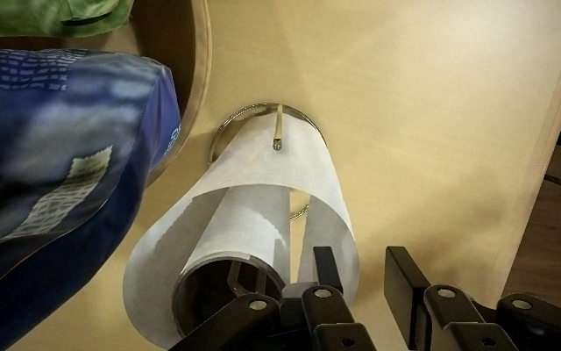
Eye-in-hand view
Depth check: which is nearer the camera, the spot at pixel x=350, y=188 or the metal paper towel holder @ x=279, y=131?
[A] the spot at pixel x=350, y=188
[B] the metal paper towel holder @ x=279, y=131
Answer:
[B] the metal paper towel holder @ x=279, y=131
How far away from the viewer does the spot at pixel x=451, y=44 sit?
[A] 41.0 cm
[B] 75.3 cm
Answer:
[A] 41.0 cm
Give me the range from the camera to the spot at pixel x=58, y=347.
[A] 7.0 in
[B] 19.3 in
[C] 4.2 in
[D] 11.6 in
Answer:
[B] 19.3 in
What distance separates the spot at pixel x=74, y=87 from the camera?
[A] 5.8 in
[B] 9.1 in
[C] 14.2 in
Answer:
[B] 9.1 in
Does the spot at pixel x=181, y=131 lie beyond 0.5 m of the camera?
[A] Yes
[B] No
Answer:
[B] No
